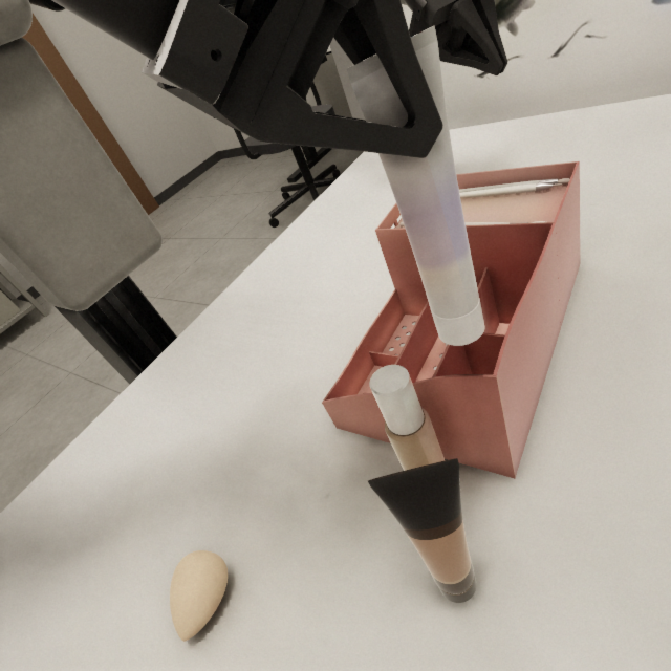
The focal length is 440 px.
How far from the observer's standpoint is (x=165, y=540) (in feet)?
1.27

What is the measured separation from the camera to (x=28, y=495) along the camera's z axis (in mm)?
498

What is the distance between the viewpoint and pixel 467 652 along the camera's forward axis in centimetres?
25.6

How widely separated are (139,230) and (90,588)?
442 millimetres

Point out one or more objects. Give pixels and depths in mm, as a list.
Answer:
- foundation tube [429,515]: 212 mm
- beige makeup sponge [193,606]: 304 mm

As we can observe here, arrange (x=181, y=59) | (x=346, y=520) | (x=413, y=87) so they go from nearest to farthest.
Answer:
(x=181, y=59), (x=413, y=87), (x=346, y=520)

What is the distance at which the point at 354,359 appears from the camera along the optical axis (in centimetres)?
42.2

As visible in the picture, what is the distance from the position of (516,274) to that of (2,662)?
53.1 cm

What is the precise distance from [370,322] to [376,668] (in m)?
0.33

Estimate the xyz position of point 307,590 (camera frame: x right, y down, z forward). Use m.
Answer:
(-0.020, 0.181, 0.314)

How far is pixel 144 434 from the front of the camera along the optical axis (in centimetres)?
50.5

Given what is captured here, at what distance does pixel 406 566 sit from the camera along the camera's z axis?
302 mm

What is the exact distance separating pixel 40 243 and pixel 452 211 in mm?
525

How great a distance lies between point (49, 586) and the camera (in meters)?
0.40

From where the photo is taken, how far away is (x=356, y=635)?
0.926 feet

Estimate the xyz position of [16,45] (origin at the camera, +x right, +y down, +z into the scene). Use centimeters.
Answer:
(-35.0, -31.8, 48.6)

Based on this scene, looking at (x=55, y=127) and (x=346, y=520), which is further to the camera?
(x=55, y=127)

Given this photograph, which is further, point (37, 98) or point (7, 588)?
point (37, 98)
